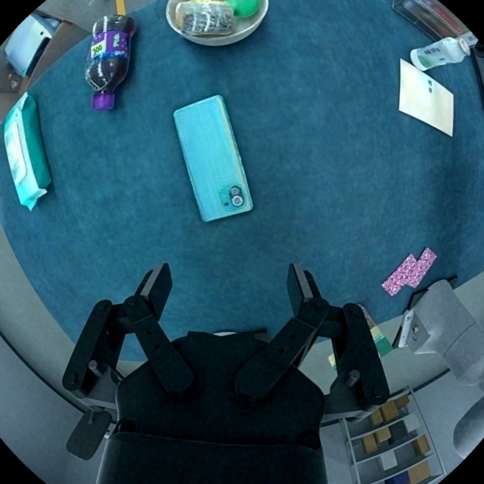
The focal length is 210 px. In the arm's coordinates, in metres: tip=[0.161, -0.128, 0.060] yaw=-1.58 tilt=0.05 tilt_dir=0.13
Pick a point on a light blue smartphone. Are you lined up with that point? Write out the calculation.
Light blue smartphone: at (211, 138)
Spot straight below the gripper: (235, 211)
Error right in the picture ≈ -0.028 m
Error up in the picture ≈ 0.097 m
Picture right, in the arm's axes = (cos(yaw), sin(yaw)) = (cos(-1.58), sin(-1.58)) = (-0.009, -1.000)
Picture up, in the arm's axes = (-sin(yaw), cos(yaw)) = (1.000, -0.009)
Move = error right × picture right + error up × picture up = -0.028 × (-0.009, -1.000) + 0.097 × (1.000, -0.009) = (0.097, 0.027) m
Target = tip + move = (0.161, -0.128) + (0.097, 0.027) = (0.258, -0.101) m
Distance to move = √(0.097² + 0.027²) = 0.101 m
Lined up (within 0.02 m)? 0.101 ≥ 0.02, so no
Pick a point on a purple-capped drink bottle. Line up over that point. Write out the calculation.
Purple-capped drink bottle: at (101, 59)
Spot straight below the gripper: (235, 211)
Error right in the picture ≈ -0.155 m
Error up in the picture ≈ 0.216 m
Picture right, in the arm's axes = (cos(yaw), sin(yaw)) = (cos(-1.58), sin(-1.58)) = (-0.009, -1.000)
Picture up, in the arm's axes = (-sin(yaw), cos(yaw)) = (1.000, -0.009)
Move = error right × picture right + error up × picture up = -0.155 × (-0.009, -1.000) + 0.216 × (1.000, -0.009) = (0.217, 0.153) m
Target = tip + move = (0.161, -0.128) + (0.217, 0.153) = (0.378, 0.025) m
Distance to move = √(0.217² + 0.153²) = 0.266 m
Lined up before moving (within 0.02 m)? 0.266 ≥ 0.02, so no
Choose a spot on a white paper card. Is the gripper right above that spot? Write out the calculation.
White paper card: at (435, 112)
Spot straight below the gripper: (235, 211)
Error right in the picture ≈ 0.329 m
Error up in the picture ≈ 0.190 m
Picture right, in the arm's axes = (cos(yaw), sin(yaw)) = (cos(-1.58), sin(-1.58)) = (-0.009, -1.000)
Picture up, in the arm's axes = (-sin(yaw), cos(yaw)) = (1.000, -0.009)
Move = error right × picture right + error up × picture up = 0.329 × (-0.009, -1.000) + 0.190 × (1.000, -0.009) = (0.187, -0.331) m
Target = tip + move = (0.161, -0.128) + (0.187, -0.331) = (0.348, -0.459) m
Distance to move = √(0.187² + (-0.331)²) = 0.380 m
Lined up (within 0.02 m)? 0.380 ≥ 0.02, so no
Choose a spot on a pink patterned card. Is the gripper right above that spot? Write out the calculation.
Pink patterned card: at (398, 276)
Spot straight below the gripper: (235, 211)
Error right in the picture ≈ 0.313 m
Error up in the picture ≈ -0.121 m
Picture right, in the arm's axes = (cos(yaw), sin(yaw)) = (cos(-1.58), sin(-1.58)) = (-0.009, -1.000)
Picture up, in the arm's axes = (-sin(yaw), cos(yaw)) = (1.000, -0.009)
Move = error right × picture right + error up × picture up = 0.313 × (-0.009, -1.000) + (-0.121) × (1.000, -0.009) = (-0.124, -0.312) m
Target = tip + move = (0.161, -0.128) + (-0.124, -0.312) = (0.037, -0.440) m
Distance to move = √((-0.124)² + (-0.312)²) = 0.336 m
Lined up (within 0.02 m)? 0.336 ≥ 0.02, so no
